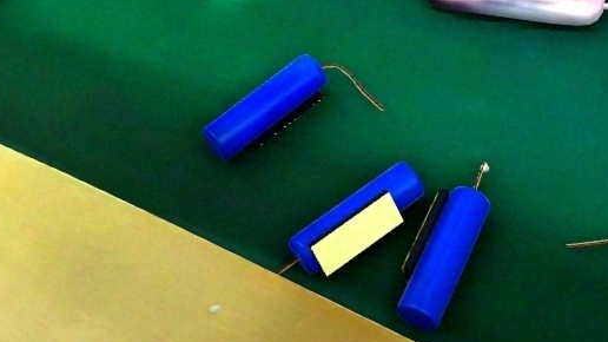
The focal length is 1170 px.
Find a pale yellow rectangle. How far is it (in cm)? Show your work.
Pixel: (352, 230)
Edges: (319, 261), (396, 206)
Apparent size = sqrt((396 - 319)^2 + (261 - 206)^2) = 95 px
Real size: about 4.4 cm
Distance = focal length * real size / apparent size = 1170 * 4.4 / 95 = 54.2 cm
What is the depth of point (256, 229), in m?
0.561
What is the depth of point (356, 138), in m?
0.584
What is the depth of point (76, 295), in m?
0.528
